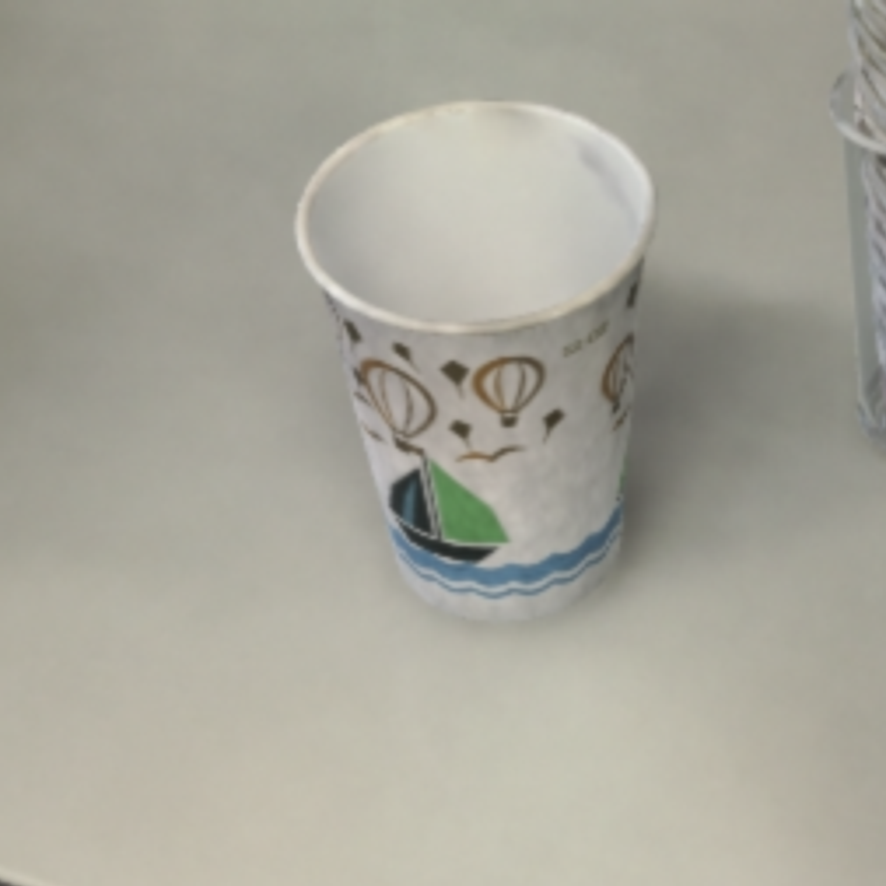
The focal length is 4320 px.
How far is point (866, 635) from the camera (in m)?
1.11
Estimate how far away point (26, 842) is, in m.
1.08
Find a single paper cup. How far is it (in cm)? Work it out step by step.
Pixel: (435, 337)
Opposite edges: (432, 605), (491, 98)
Size in the image = sqrt((491 - 432)^2 + (605 - 98)^2) = 510 px
Real size ≈ 13.2 cm
Depth = focal length * real size / size in the image = 4320 * 13.2 / 510 = 111.8 cm
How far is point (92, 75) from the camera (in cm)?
130.1
